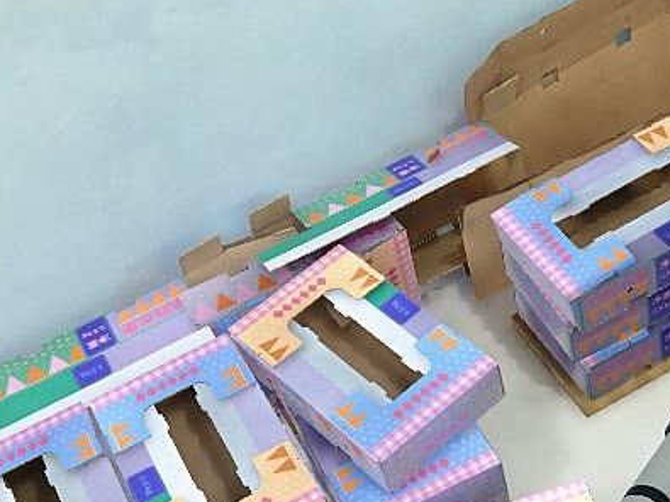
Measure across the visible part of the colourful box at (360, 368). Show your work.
Real size ≈ 26.3 cm
Edges: (311, 425), (418, 303)
Size in the image = √((418 − 311)² + (425 − 303)²) = 162 px
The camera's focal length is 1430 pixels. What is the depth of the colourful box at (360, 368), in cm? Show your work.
Depth = focal length × real size ÷ size in the image = 1430 × 26.3 ÷ 162 = 232.2 cm
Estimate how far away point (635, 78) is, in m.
2.825
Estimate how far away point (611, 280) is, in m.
2.288
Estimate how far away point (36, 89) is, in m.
2.224
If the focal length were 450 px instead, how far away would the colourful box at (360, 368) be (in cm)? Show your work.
Depth = focal length × real size ÷ size in the image = 450 × 26.3 ÷ 162 = 73.1 cm
